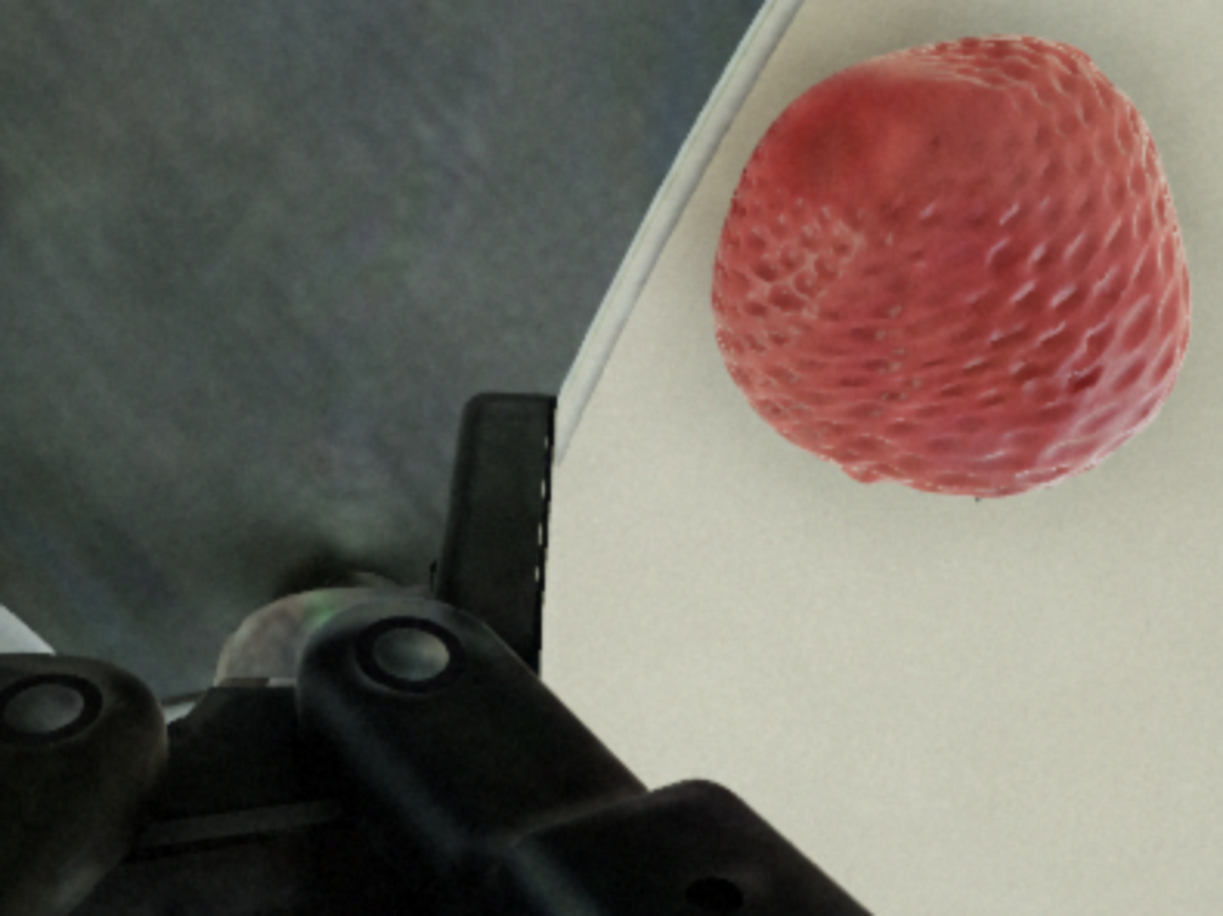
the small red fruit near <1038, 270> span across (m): 0.043
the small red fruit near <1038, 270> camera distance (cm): 18.7
